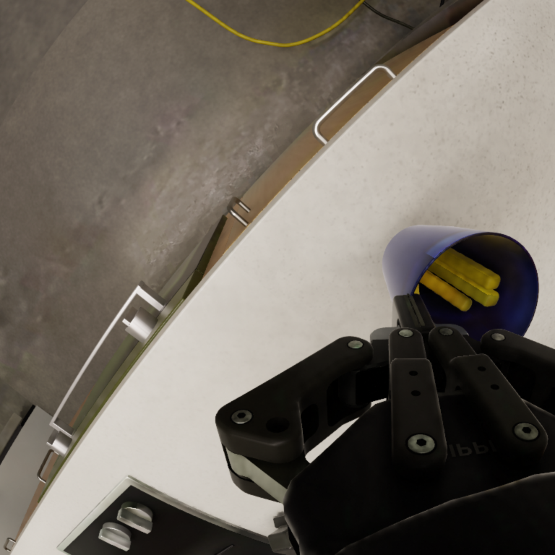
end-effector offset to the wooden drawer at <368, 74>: Left: 0 centimeters, then up: 15 centimeters, then forward: 23 centimeters
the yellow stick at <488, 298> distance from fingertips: 6 centimeters
